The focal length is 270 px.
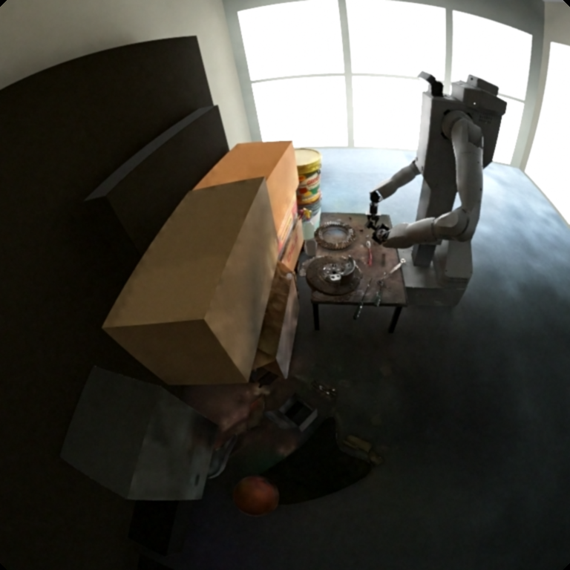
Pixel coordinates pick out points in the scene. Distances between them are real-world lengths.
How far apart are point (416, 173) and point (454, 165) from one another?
0.461 metres

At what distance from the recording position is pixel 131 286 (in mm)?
749

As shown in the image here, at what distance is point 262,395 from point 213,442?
425 mm

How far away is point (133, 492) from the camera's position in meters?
0.590

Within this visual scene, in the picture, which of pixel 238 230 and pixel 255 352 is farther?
pixel 255 352

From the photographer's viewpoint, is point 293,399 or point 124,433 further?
point 293,399

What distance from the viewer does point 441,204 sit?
1283mm

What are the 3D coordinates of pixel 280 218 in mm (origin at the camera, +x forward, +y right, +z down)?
(1537, -28, -379)

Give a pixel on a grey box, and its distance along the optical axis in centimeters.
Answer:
(137,452), 66.3 centimeters

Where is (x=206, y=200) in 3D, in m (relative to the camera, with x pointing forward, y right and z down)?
(1.005, -0.305, -0.328)

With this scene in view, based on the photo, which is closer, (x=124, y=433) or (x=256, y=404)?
(x=124, y=433)

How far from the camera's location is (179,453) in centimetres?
88.3

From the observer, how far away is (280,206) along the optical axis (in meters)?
1.510

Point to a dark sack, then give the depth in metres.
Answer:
(318,462), 1.179 metres

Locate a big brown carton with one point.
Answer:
[159, 318]

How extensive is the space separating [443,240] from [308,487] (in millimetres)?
1644

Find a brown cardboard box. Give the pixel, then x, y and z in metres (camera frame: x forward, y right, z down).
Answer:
(277, 315), at (1.186, -0.031, 0.130)

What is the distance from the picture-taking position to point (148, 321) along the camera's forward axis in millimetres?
652

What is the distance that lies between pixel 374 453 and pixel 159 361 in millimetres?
1156

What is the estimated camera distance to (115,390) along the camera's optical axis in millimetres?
812

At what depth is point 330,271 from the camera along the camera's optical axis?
150.7 centimetres
